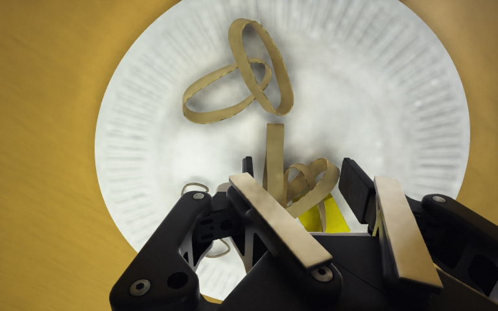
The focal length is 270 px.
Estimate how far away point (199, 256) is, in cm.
11.4
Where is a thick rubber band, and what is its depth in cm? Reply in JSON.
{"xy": [236, 51], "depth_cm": 12.9}
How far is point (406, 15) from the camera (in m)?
0.131
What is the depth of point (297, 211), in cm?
16.3
